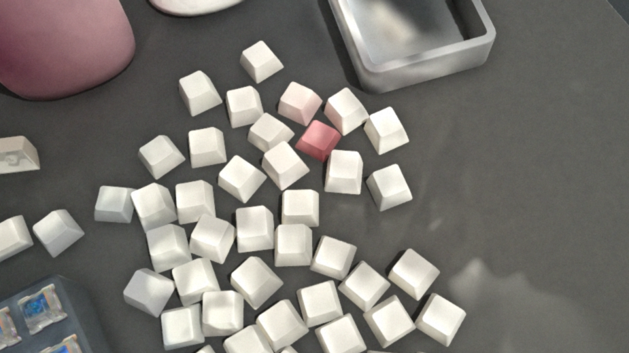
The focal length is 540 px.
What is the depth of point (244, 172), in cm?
27.0
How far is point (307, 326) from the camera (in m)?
0.250
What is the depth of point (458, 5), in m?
0.311
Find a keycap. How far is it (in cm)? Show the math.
Pixel: (341, 333)
Edge pixels: (322, 348), (358, 331)
Size in pixels = sqrt((358 - 322)**2 + (348 - 331)**2) = 40 px
True size ~ 1.8 cm
Distance from the camera = focal length * true size / size in pixels = 540 * 1.8 / 40 = 24.3 cm
